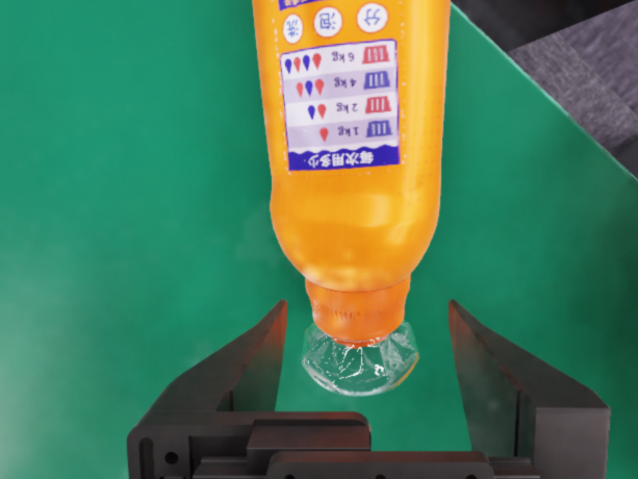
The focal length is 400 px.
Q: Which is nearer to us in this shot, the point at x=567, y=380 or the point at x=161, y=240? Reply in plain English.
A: The point at x=567, y=380, by the look of it.
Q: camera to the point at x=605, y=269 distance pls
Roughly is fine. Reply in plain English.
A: Estimated at 22 cm.
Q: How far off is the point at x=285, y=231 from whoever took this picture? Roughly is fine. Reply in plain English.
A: Approximately 18 cm.
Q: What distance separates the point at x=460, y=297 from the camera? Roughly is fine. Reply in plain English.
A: I'd say 24 cm.
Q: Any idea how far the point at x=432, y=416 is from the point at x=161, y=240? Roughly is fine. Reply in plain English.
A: I get 22 cm.
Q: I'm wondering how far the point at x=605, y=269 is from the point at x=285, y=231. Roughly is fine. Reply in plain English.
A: Best guess: 18 cm.
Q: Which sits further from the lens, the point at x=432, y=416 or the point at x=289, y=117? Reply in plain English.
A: The more distant is the point at x=432, y=416.
